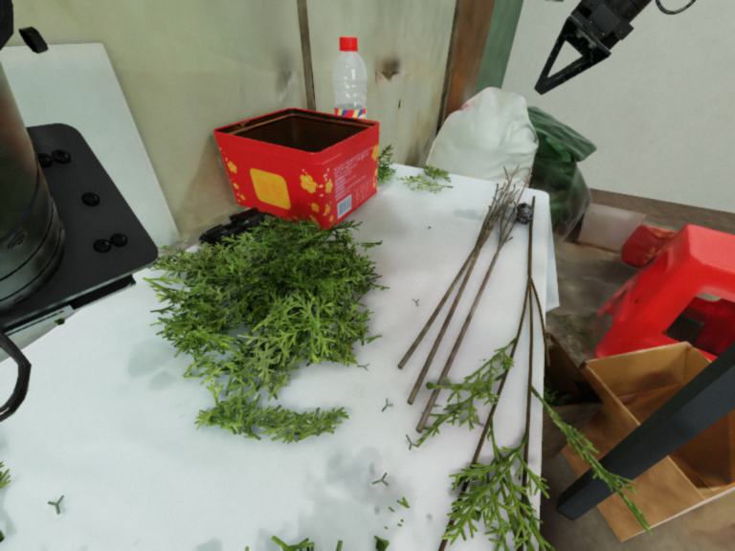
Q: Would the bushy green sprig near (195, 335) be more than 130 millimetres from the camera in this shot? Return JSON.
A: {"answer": true}
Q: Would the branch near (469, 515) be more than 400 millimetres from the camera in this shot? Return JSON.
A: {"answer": false}
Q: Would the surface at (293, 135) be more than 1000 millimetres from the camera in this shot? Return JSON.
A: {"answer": false}
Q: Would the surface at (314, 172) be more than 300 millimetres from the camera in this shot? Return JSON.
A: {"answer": true}
